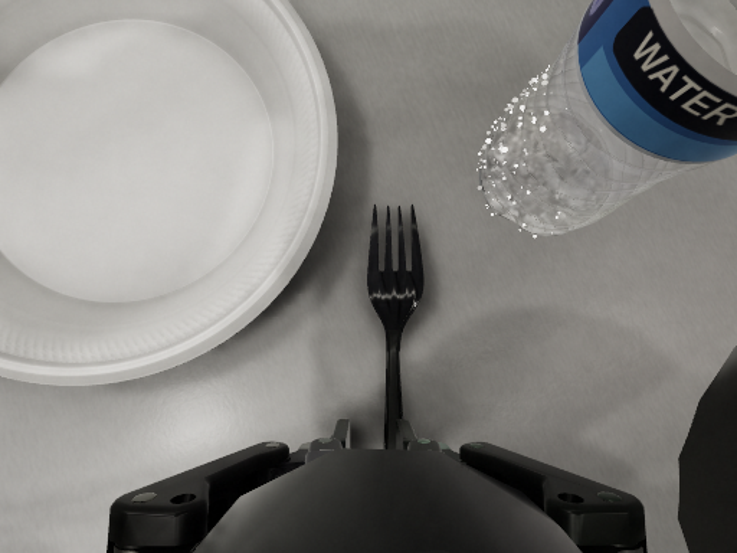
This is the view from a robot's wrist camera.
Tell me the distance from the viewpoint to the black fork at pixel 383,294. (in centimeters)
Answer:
The camera is 18.7 centimeters from the black fork at pixel 383,294.
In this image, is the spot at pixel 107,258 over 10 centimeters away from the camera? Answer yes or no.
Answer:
Yes
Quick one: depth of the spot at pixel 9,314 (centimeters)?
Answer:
Estimated at 17.8 centimeters.
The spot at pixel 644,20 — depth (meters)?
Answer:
0.088 meters.
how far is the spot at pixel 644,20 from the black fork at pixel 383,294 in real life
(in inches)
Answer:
Estimated: 5.2 inches.
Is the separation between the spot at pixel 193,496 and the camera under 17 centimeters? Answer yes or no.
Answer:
Yes
